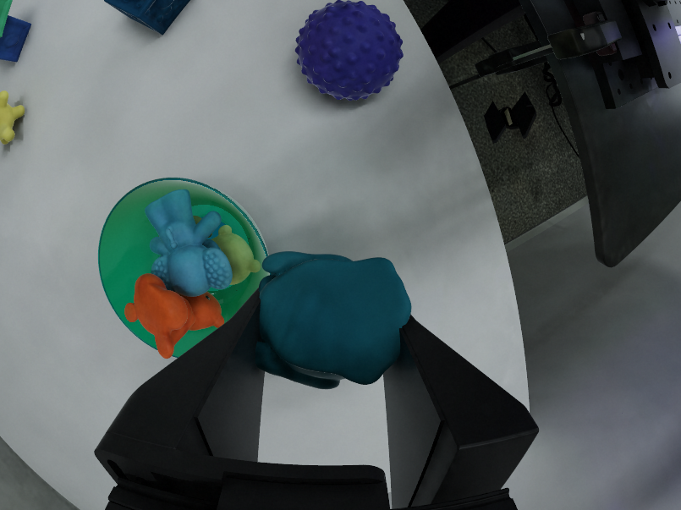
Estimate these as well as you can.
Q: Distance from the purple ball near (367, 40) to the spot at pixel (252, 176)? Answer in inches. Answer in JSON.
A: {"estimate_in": 6.2}
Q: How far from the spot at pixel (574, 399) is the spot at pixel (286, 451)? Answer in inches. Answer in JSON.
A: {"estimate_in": 20.8}
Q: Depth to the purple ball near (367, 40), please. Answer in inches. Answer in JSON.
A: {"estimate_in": 7.0}
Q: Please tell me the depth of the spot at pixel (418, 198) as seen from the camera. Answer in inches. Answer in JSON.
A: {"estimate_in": 11.7}
